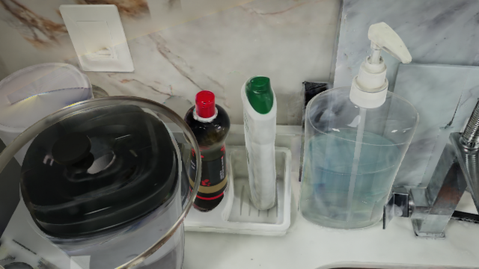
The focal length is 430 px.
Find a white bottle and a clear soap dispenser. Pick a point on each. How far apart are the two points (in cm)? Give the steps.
White bottle: at (257, 131), depth ≈ 61.5 cm
Clear soap dispenser: at (348, 155), depth ≈ 59.3 cm
Offset in the image plane ≈ 12.8 cm
Depth offset = 61.5 - 59.3 = 2.2 cm
Distance = sqrt(offset in the image plane^2 + depth offset^2) = sqrt(12.8^2 + 2.2^2) = 13.0 cm
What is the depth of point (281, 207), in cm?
77.7
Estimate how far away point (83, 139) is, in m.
0.438
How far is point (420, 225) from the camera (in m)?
0.720
